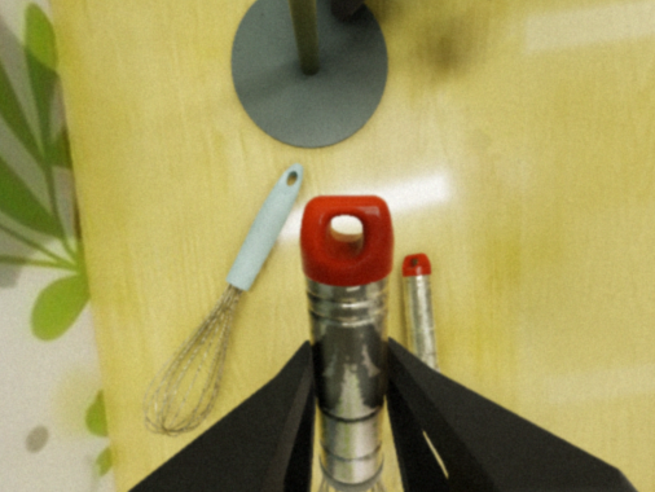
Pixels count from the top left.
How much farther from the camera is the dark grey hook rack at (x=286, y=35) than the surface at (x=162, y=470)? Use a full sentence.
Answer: The depth gap between the surface at (x=162, y=470) and the farther dark grey hook rack at (x=286, y=35) is 26.7 centimetres.
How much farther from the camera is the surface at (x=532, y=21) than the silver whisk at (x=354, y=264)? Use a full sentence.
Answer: The depth gap between the silver whisk at (x=354, y=264) and the farther surface at (x=532, y=21) is 23.4 centimetres.
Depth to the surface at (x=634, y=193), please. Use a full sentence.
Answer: The surface at (x=634, y=193) sits 30.2 centimetres from the camera.
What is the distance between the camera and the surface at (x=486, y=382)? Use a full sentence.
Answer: The depth of the surface at (x=486, y=382) is 29.4 centimetres.
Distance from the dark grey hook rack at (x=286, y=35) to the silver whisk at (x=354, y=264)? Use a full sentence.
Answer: Measured point to point, the silver whisk at (x=354, y=264) and the dark grey hook rack at (x=286, y=35) are 30.0 centimetres apart.
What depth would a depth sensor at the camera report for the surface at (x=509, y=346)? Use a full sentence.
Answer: In this image, the depth of the surface at (x=509, y=346) is roughly 29.5 centimetres.
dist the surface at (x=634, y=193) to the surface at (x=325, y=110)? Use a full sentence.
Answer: Measured in 3D, the distance from the surface at (x=634, y=193) to the surface at (x=325, y=110) is 30.6 centimetres.
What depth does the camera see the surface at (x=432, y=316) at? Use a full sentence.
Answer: The surface at (x=432, y=316) sits 27.0 centimetres from the camera.
